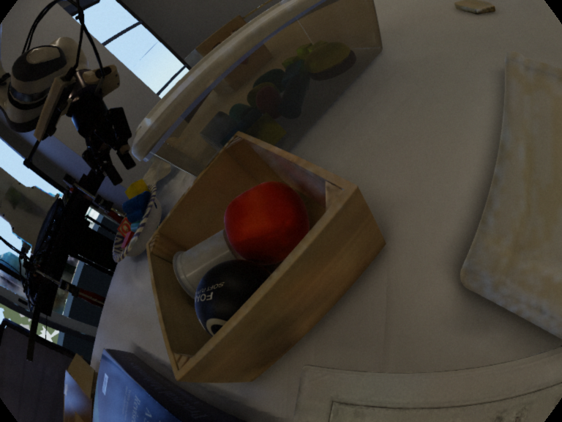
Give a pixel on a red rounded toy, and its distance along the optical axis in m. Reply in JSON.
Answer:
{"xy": [271, 223], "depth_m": 0.135}

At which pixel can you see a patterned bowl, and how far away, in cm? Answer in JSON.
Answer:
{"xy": [148, 223], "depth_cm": 31.3}

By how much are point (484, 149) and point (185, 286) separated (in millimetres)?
238

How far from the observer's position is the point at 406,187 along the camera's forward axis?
14.3 centimetres

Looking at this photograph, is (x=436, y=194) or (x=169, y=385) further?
(x=169, y=385)

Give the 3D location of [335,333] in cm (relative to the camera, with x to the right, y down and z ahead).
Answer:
(3.2, 7.3, 12.2)

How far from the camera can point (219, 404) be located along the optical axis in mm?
131

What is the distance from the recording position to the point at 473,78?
143mm

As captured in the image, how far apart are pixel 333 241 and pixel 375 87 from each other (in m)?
0.20

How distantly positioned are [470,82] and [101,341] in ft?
2.15

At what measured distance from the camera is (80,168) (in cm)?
117.9

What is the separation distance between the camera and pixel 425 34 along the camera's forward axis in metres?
0.22

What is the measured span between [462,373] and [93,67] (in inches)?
82.60

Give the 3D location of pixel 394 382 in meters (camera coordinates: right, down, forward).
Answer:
(0.059, 0.089, 0.087)

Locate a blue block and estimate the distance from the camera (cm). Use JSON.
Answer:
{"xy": [131, 209], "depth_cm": 30.6}

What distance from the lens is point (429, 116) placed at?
157 millimetres

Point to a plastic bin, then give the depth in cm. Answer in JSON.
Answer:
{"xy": [258, 97], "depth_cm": 18.2}

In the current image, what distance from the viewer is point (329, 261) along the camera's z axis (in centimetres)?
10.5

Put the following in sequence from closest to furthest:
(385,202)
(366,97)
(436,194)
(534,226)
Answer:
(534,226) → (436,194) → (385,202) → (366,97)

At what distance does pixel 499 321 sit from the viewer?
0.07m

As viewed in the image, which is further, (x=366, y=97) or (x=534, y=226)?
(x=366, y=97)
